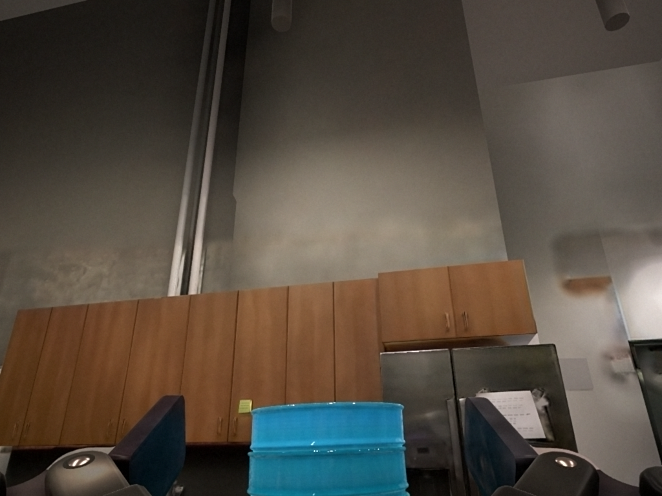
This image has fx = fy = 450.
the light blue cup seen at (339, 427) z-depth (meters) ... 0.185
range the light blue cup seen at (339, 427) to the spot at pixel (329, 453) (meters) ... 0.011
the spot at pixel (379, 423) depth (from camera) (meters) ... 0.192
